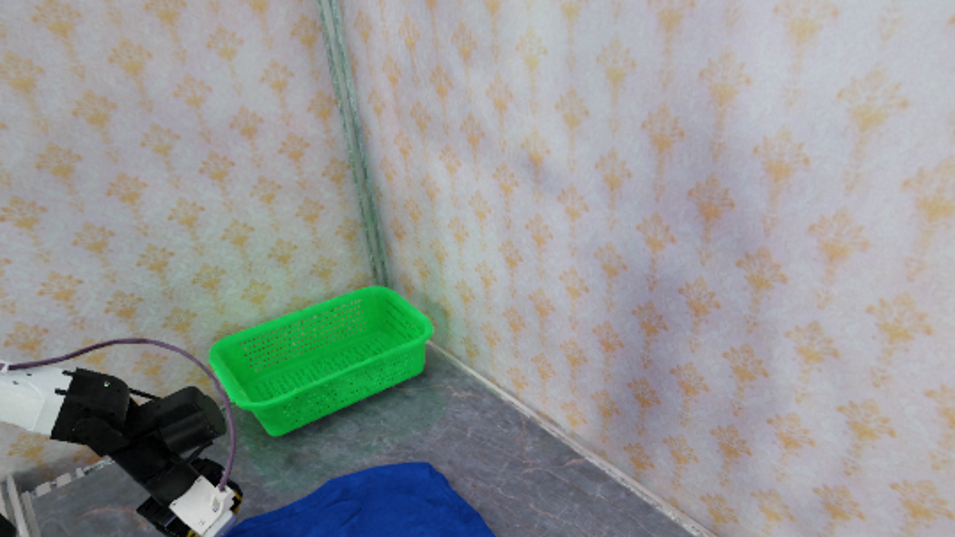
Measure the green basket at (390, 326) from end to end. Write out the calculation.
Physical size: about 37.0 cm
Edges: (230, 396), (420, 311)
Apparent size = sqrt((420 - 230)^2 + (396 - 311)^2) = 208 px
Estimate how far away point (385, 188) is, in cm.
125.9
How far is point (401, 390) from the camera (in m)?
1.205
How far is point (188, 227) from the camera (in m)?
1.109
